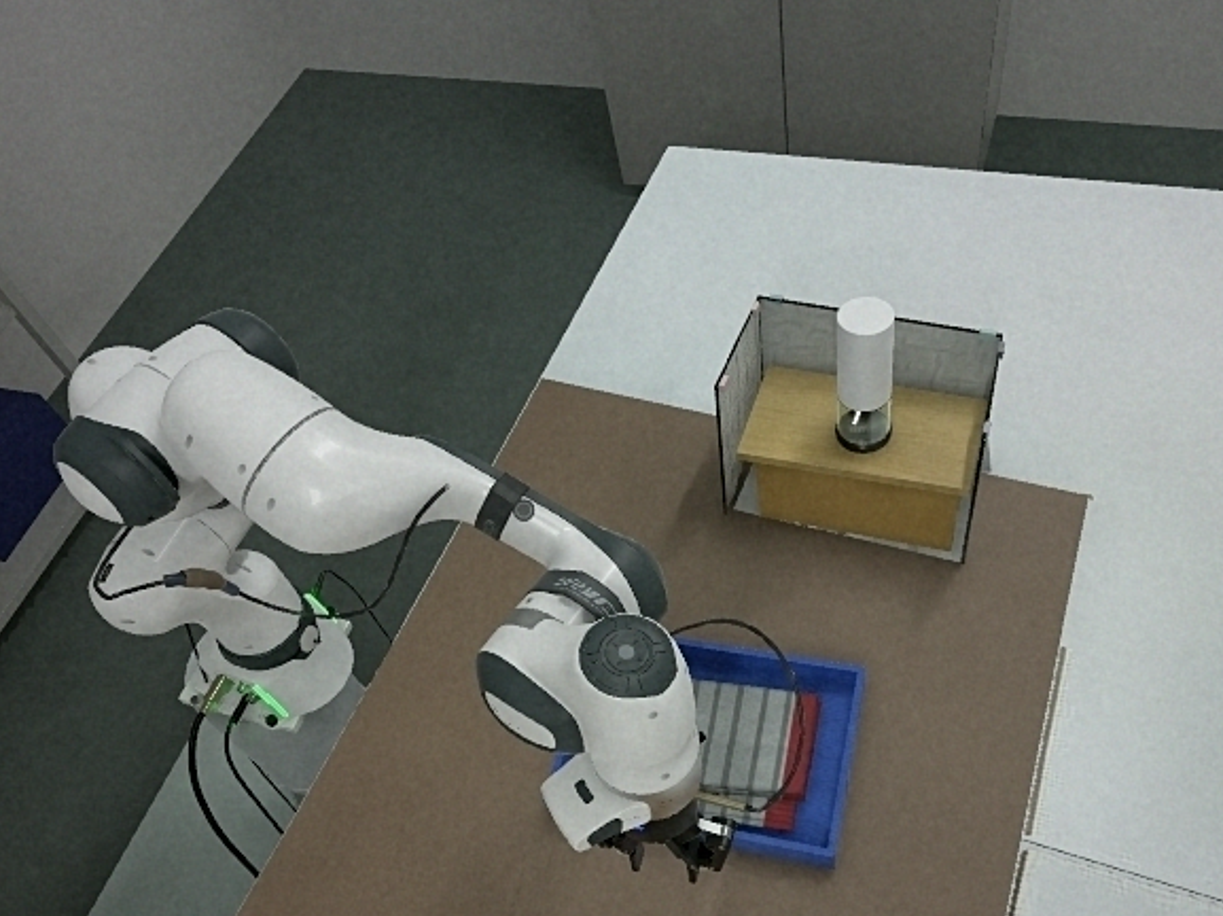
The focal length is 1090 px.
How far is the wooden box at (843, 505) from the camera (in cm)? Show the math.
Physical size ~ 24.3 cm
Edge pixels: (756, 491), (955, 523)
Size in pixels = sqrt((955 - 756)**2 + (523 - 491)**2) = 202 px
Depth = focal length * physical size / size in pixels = 1090 * 24.3 / 202 = 131.1 cm
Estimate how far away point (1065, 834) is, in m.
1.13
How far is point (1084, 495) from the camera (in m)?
1.36
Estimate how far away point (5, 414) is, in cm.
231.9
